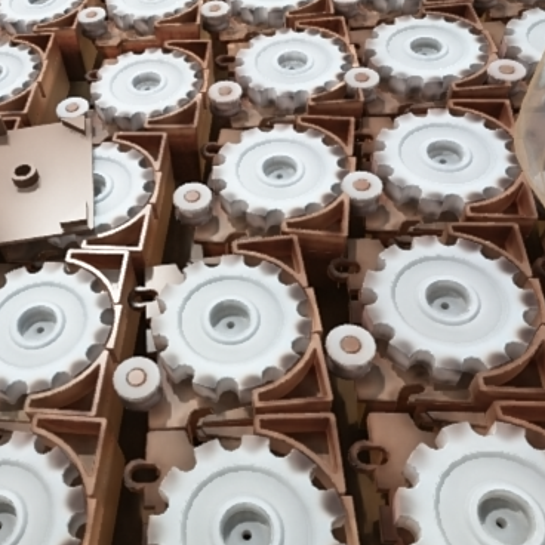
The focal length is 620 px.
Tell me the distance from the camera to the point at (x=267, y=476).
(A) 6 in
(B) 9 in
A

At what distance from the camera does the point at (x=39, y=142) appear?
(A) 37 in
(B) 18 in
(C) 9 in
C

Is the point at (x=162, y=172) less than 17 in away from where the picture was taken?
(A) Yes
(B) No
A

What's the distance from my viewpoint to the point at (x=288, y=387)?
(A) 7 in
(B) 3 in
A

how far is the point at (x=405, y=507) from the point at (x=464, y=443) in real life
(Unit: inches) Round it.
1 in

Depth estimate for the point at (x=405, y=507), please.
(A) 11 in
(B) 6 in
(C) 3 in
B

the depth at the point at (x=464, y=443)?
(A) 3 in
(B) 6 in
B

